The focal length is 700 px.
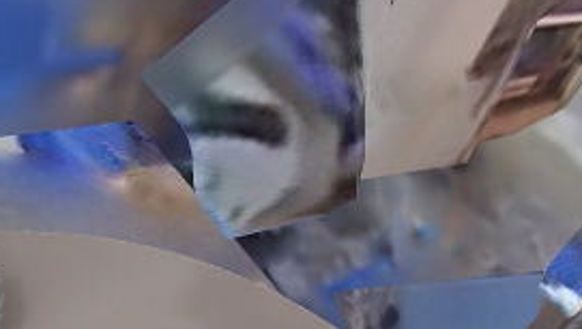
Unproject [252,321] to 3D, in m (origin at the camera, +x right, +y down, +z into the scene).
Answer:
(-0.015, 0.061, 0.269)

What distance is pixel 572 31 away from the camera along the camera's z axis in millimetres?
319

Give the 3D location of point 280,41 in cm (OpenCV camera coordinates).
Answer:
(-0.3, -3.2, 18.8)

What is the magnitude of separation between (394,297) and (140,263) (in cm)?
16.2

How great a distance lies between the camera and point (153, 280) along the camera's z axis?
26.8 centimetres

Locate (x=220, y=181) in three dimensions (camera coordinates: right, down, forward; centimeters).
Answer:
(-2.0, 0.5, 19.6)

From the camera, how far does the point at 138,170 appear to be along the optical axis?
52.0 centimetres

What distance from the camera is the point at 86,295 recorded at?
25.1 centimetres

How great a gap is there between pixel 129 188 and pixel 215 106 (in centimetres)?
33.0

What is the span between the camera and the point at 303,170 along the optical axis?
18.4 cm

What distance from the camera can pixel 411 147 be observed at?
257mm

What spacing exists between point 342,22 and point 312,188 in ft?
0.159

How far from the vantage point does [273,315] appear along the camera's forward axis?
276mm

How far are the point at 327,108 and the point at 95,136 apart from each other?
1.270 ft

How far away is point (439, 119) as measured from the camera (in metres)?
0.256

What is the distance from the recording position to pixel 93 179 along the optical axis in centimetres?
49.5
